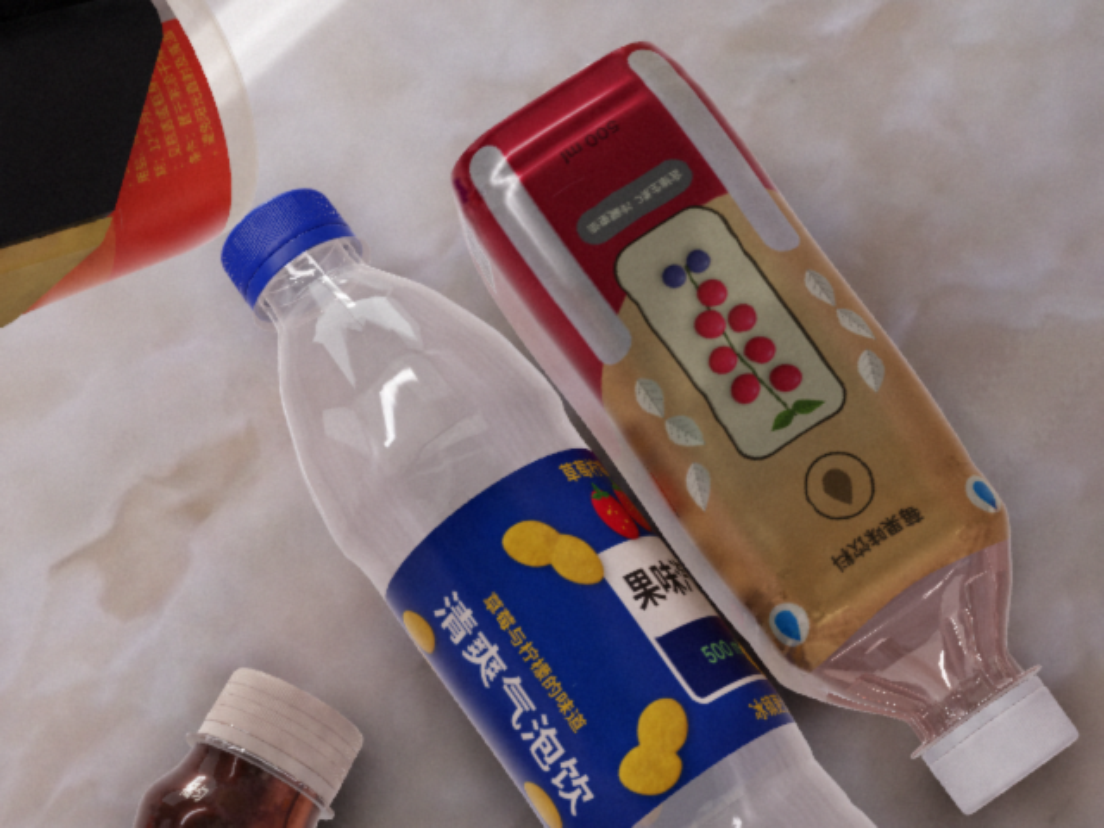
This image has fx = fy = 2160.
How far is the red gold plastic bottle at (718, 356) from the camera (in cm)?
47.1
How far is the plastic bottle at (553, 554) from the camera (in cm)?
47.4
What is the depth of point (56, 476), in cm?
53.7
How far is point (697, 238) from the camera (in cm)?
47.1
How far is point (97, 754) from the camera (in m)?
0.514
